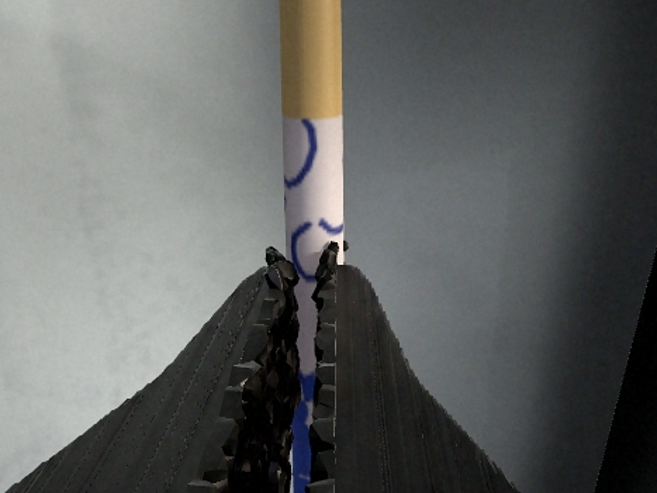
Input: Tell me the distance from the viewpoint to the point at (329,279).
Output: Maybe 10.1 cm.
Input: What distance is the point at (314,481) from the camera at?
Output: 6.8 cm or so.
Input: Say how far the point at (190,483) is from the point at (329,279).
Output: About 4.0 cm, straight-line.
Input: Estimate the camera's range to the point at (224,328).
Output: Looks like 9.2 cm.
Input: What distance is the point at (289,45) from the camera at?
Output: About 10.6 cm from the camera.
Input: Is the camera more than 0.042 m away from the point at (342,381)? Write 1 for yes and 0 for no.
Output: 1
